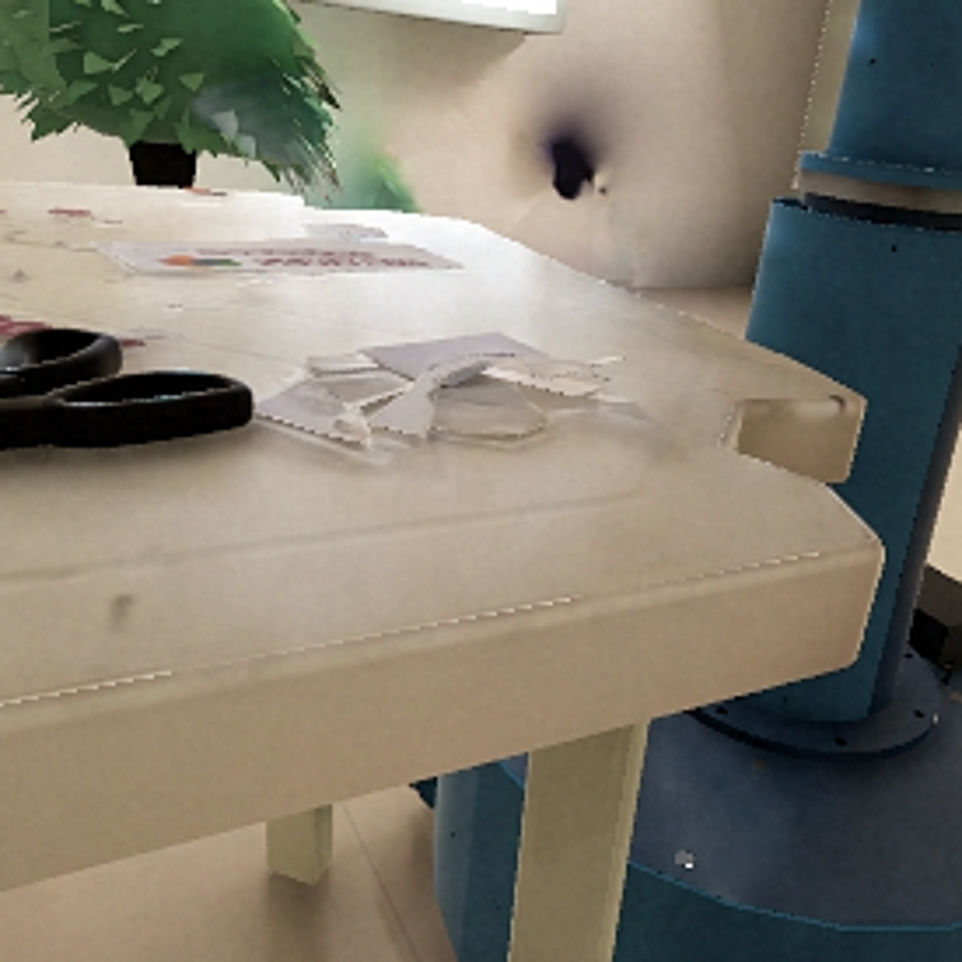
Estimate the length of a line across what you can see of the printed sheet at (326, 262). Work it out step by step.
Real span ≈ 17.2 cm
Edge pixels: (119, 258), (461, 266)
Span in pixels = √((461 - 119)² + (266 - 258)²) = 342 px
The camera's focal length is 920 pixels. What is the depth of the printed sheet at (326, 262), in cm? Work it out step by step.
Distance from the camera = focal length · real span / span in pixels = 920 · 17.2 / 342 = 46.3 cm
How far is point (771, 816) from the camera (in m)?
0.607
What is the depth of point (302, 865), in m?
0.845
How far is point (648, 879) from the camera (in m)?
0.554
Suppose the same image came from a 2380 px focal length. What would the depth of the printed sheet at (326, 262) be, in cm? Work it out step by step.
Distance from the camera = focal length · real span / span in pixels = 2380 · 17.2 / 342 = 119.7 cm
